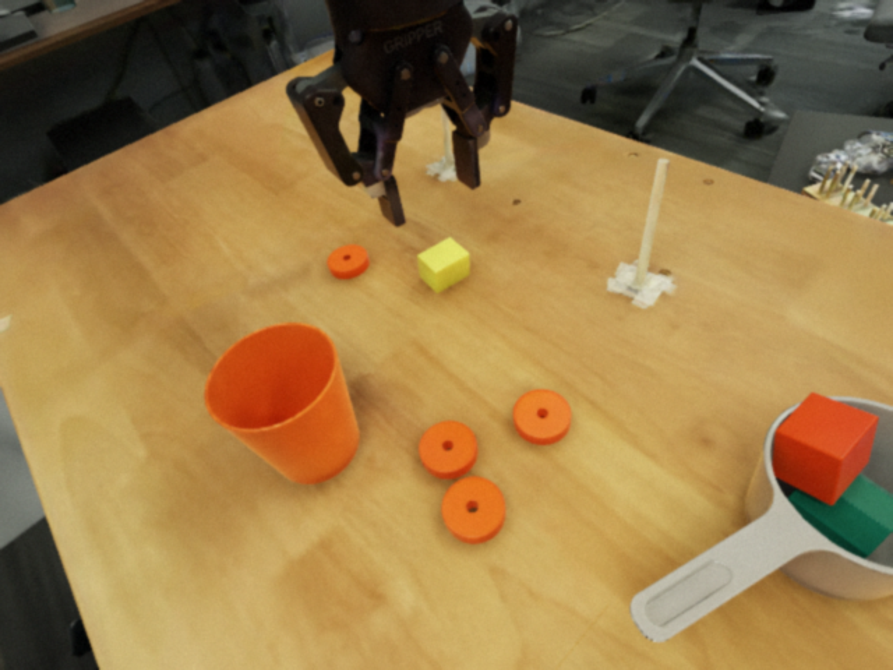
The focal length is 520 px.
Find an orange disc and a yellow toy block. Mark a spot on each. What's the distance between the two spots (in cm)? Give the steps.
Orange disc: pixel (479, 532), depth ≈ 29.4 cm
Yellow toy block: pixel (444, 271), depth ≈ 42.3 cm
Gap in the image plane ≈ 16.3 cm
Depth gap = 42.3 − 29.4 = 12.9 cm
Total distance = √(gap in the image plane² + depth gap²) = √(16.3² + 12.9²) = 20.8 cm
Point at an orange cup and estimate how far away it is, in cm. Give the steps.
Position in the image: (261, 387)
Edge pixels: (231, 346), (358, 446)
Size in the image = √((358 − 231)² + (446 − 346)²) = 162 px
Physical size ≈ 10.2 cm
Distance = focal length × physical size / size in the image = 520 × 10.2 / 162 = 32.7 cm
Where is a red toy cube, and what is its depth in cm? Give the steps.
Position in the image: (828, 447)
Edge pixels: (800, 489), (843, 403)
Size in the image = √((843 − 800)² + (489 − 403)²) = 96 px
Physical size ≈ 4.5 cm
Distance = focal length × physical size / size in the image = 520 × 4.5 / 96 = 24.4 cm
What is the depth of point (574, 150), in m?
0.55
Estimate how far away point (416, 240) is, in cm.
49.2
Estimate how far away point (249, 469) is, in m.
0.35
